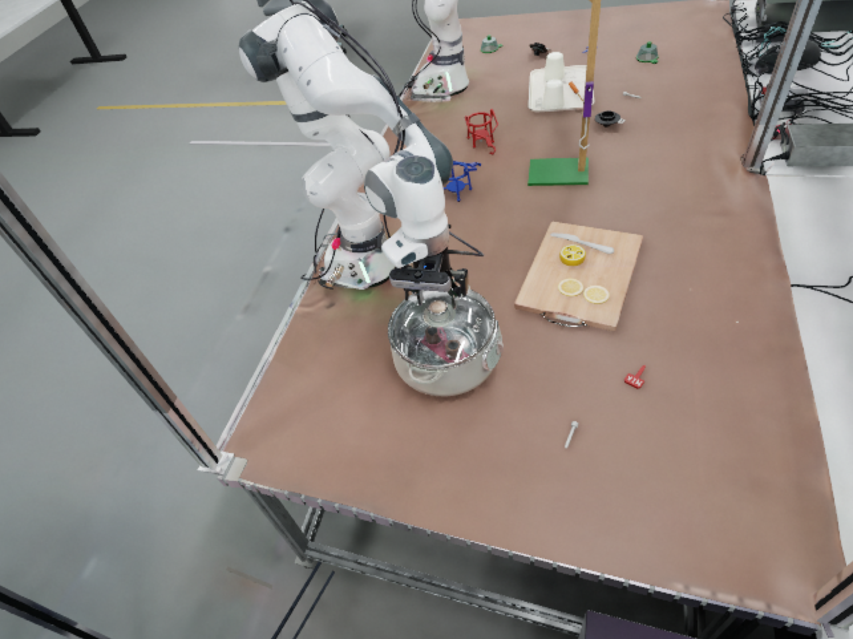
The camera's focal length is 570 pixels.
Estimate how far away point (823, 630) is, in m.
0.896
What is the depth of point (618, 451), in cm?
114.4
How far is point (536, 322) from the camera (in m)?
1.404
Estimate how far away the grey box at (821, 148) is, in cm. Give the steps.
Physical size ≈ 12.7 cm
Opposite edges: (821, 123), (822, 166)
Size in pixels = √((822 - 821)² + (166 - 123)²) = 43 px
Depth = focal length · physical size / size in pixels = 570 · 12.7 / 43 = 168.3 cm
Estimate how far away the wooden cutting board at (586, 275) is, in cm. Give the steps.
Physical size ≈ 24.3 cm
Opposite edges: (534, 260), (628, 288)
Size in pixels = √((628 - 534)² + (288 - 260)²) = 98 px
Depth = focal length · physical size / size in pixels = 570 · 24.3 / 98 = 141.3 cm
